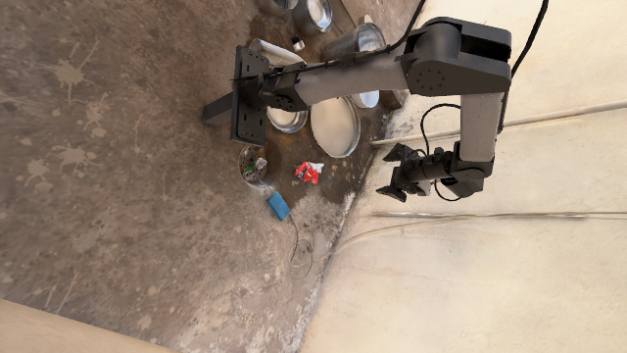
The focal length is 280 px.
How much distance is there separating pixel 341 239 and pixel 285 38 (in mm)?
752

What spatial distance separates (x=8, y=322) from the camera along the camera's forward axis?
391 mm

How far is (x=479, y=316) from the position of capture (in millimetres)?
667

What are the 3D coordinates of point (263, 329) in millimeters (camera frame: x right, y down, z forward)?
(-150, 455, 828)

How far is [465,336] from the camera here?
2.163 ft

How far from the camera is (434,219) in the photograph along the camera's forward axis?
0.892m

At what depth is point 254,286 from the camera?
82.4 centimetres

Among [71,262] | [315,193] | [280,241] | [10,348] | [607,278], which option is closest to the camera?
[10,348]

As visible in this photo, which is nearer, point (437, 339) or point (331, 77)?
point (331, 77)

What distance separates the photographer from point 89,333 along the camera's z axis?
0.494 meters

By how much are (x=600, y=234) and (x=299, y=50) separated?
37.56 inches

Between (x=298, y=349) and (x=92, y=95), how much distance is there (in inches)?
35.06

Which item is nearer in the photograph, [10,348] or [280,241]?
[10,348]

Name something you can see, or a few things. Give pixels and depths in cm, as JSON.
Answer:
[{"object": "round steel food tin", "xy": [305, 23], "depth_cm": 94.8}, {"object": "white wall pipe", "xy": [534, 120], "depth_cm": 86.3}, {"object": "red snack wrapper", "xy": [309, 169], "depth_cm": 101.6}, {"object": "blue rectangular block", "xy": [278, 206], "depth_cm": 89.3}]

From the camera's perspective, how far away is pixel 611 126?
2.428 feet

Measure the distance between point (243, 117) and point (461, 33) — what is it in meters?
0.411

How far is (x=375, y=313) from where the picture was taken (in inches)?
32.37

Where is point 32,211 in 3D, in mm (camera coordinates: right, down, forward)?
(-506, 63, 503)
